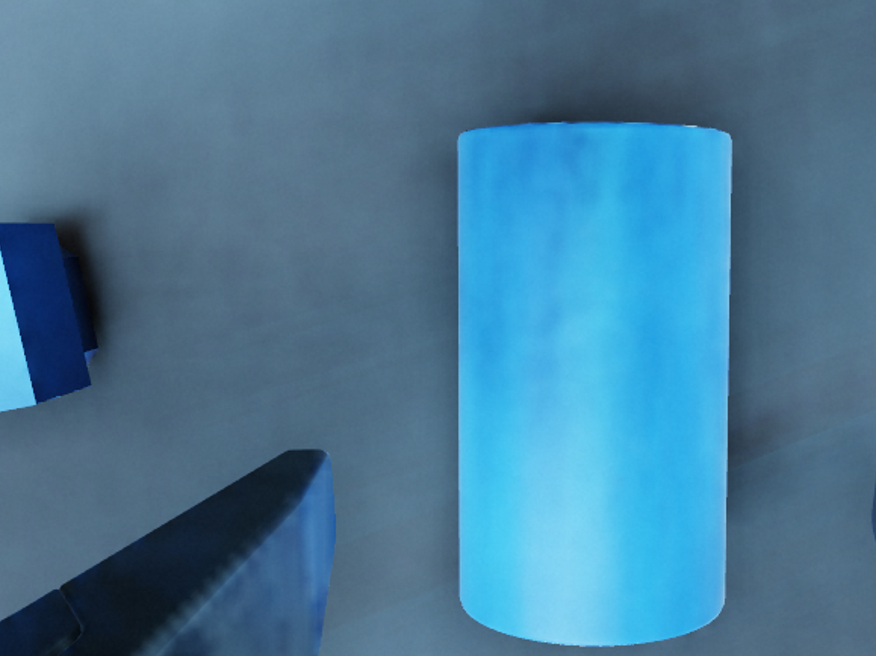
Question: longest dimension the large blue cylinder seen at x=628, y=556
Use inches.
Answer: It's about 2.2 in long.

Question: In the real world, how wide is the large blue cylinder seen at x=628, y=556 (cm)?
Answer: My estimate is 3.1 cm.

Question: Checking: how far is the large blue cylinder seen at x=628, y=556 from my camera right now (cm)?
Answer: I'd estimate 12.0 cm.

